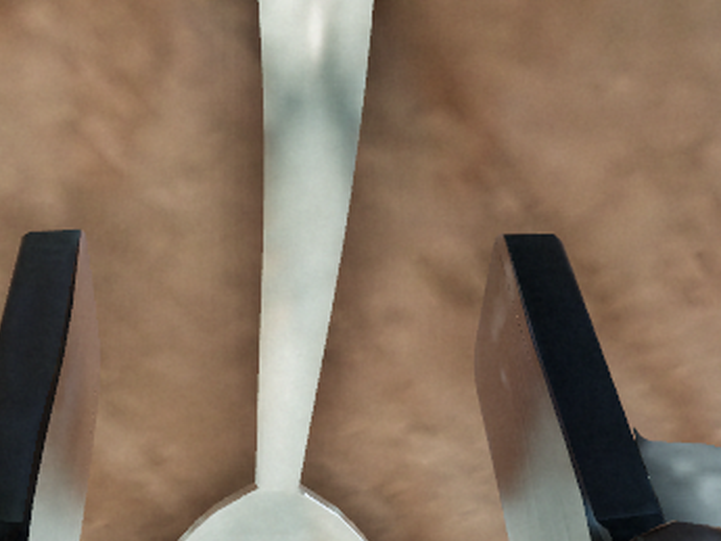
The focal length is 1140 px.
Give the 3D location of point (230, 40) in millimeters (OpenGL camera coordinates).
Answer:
(-14, 25, -121)

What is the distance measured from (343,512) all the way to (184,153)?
2.74 inches

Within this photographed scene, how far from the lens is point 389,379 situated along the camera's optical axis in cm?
15.7

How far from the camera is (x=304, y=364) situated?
0.452 ft

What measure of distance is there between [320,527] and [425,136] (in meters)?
0.070

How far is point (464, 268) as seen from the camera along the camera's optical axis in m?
0.145

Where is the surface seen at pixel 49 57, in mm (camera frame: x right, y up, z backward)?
(-34, 23, -120)

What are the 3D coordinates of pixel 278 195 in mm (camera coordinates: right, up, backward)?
(-8, 8, -117)

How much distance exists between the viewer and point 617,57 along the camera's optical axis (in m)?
0.126

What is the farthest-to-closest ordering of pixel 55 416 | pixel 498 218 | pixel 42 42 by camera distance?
pixel 498 218, pixel 42 42, pixel 55 416

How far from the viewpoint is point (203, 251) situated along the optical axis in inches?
5.51

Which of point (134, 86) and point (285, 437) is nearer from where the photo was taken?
point (134, 86)

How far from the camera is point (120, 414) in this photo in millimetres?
158

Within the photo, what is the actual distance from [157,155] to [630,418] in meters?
0.078

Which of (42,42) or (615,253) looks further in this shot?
(615,253)

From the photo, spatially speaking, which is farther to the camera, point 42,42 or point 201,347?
point 201,347

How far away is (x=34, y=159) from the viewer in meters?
0.129

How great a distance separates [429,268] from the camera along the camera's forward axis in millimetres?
144

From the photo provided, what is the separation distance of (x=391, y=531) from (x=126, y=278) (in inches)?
2.49

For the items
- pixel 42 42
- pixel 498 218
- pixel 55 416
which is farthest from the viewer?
pixel 498 218

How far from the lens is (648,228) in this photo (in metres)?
0.142

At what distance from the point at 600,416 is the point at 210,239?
0.186 feet
